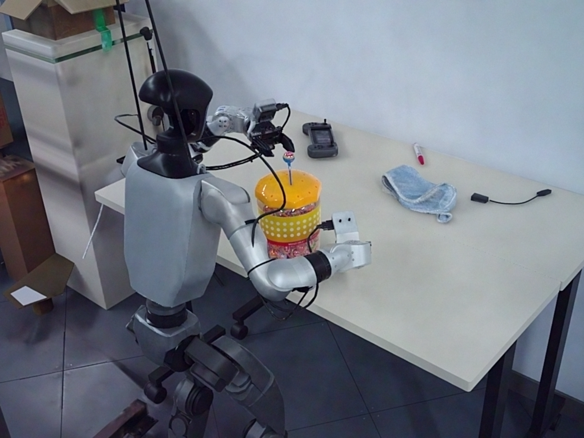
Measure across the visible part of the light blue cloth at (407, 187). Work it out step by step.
Real size ≈ 21.5 cm
Edges: (382, 176), (453, 207)
Apparent size = √((453 - 382)² + (207 - 176)²) = 77 px
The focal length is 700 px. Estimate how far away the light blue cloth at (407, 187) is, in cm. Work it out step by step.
Distance = focal length × real size / apparent size = 700 × 21.5 / 77 = 195.5 cm
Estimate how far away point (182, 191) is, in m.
1.358
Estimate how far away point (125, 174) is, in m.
1.508
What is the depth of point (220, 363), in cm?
152.7
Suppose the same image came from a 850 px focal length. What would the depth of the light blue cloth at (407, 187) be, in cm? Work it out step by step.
Distance = focal length × real size / apparent size = 850 × 21.5 / 77 = 237.3 cm
